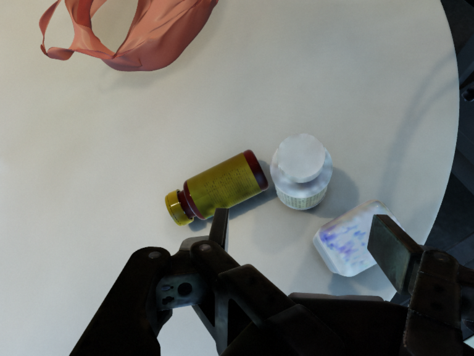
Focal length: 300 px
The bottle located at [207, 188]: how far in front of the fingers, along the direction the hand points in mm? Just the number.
135

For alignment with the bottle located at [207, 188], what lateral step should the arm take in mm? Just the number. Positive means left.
66

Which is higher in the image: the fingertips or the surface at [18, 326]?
the fingertips

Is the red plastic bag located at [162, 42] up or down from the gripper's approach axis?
up

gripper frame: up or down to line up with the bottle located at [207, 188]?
down

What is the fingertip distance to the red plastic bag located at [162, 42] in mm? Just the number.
311

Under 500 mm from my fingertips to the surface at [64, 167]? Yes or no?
yes

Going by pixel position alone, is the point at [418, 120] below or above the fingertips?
above

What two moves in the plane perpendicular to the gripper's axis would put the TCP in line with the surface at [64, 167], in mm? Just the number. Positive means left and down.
(273, 42)

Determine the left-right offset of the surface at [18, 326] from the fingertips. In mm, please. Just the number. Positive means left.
297

